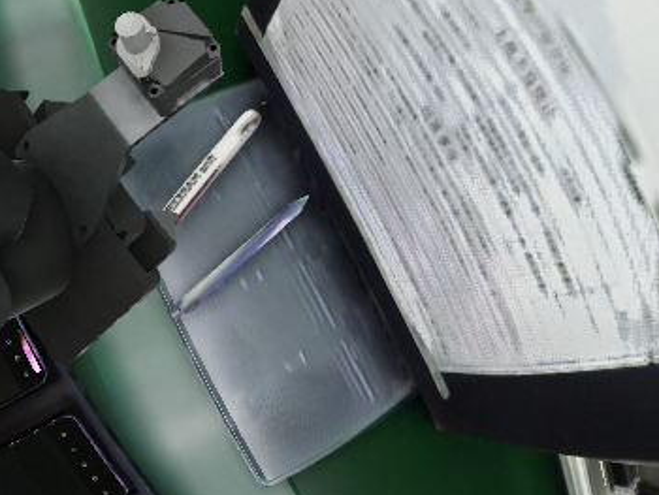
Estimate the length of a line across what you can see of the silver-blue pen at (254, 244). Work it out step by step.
Physical span ≈ 14.3 cm
Endpoints: (173, 316), (308, 198)
Span in the image = sqrt((308 - 173)^2 + (316 - 198)^2) = 179 px
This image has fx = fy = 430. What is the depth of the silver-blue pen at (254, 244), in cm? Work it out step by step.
Depth = focal length * physical span / span in the image = 430 * 14.3 / 179 = 34.4 cm
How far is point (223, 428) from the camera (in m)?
0.301
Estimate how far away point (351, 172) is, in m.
0.300
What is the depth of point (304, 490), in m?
0.302
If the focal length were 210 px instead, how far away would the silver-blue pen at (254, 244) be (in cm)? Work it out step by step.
Depth = focal length * physical span / span in the image = 210 * 14.3 / 179 = 16.8 cm
